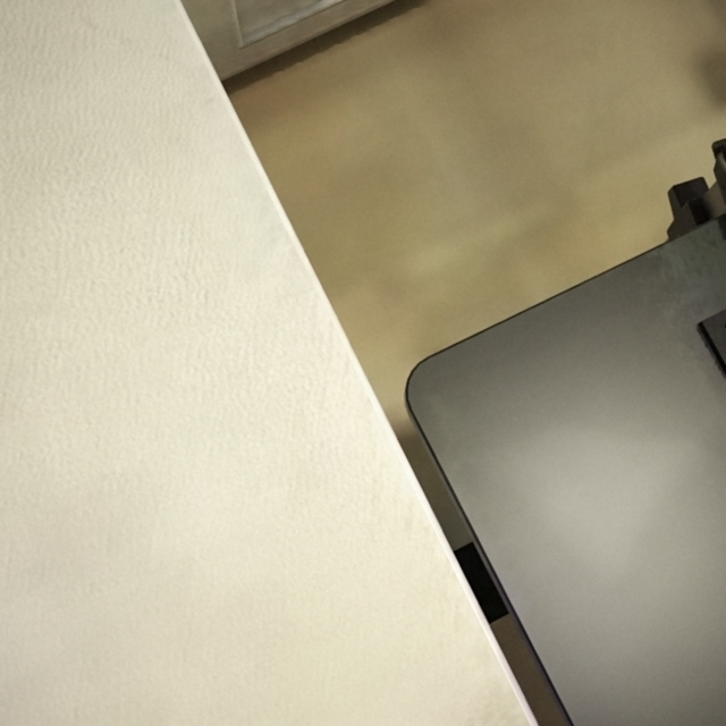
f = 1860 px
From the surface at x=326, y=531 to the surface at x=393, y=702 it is 74 millimetres.
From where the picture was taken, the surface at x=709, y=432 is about 952 millimetres away.
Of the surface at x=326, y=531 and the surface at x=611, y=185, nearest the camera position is the surface at x=326, y=531.
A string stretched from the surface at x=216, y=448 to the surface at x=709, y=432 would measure 305 millimetres.
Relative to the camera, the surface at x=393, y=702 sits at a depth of 743 millimetres.
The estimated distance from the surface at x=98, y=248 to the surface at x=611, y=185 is 1040 millimetres.
